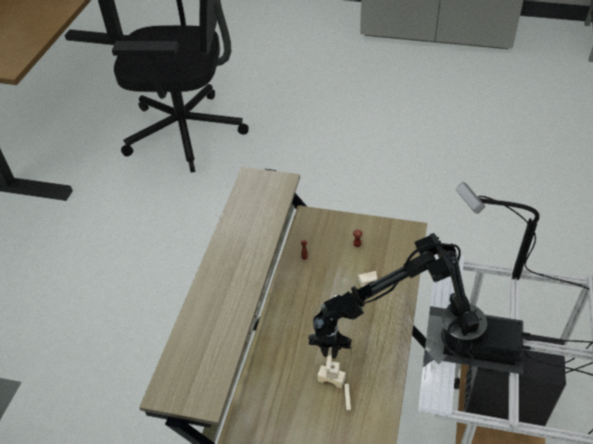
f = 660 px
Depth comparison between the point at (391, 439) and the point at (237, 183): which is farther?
The more distant is the point at (237, 183).

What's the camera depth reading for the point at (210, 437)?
5.1 feet from the camera.

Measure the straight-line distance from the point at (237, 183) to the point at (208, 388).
It comes to 2.2 feet.

